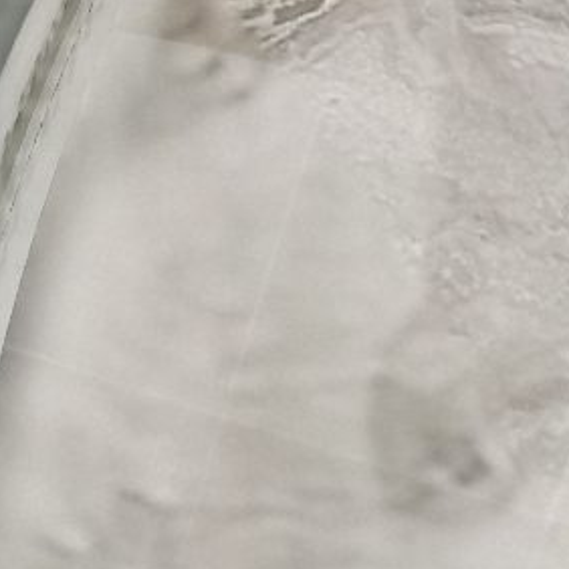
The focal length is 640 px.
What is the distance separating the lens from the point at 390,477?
0.103 metres

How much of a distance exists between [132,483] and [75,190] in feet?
0.172

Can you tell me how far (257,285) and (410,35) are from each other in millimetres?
53

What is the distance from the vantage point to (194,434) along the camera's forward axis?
10.5cm

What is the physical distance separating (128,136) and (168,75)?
0.52 inches

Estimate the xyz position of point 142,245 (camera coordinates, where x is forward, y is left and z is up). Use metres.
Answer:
(0.108, 0.024, 0.007)

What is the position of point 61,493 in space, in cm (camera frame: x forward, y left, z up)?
(10.5, 4.0, -3.6)

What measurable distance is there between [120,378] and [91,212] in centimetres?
2.9

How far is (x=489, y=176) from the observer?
0.107 meters

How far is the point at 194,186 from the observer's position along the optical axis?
10.9 centimetres

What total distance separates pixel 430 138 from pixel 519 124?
17 millimetres

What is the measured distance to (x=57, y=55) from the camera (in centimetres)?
17.3

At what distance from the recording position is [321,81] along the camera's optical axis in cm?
11.0

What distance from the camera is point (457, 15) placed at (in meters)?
0.110

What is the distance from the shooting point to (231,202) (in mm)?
108

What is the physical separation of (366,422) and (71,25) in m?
0.145

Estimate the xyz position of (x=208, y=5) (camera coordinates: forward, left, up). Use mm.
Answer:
(112, 14, 52)

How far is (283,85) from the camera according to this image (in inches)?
4.33
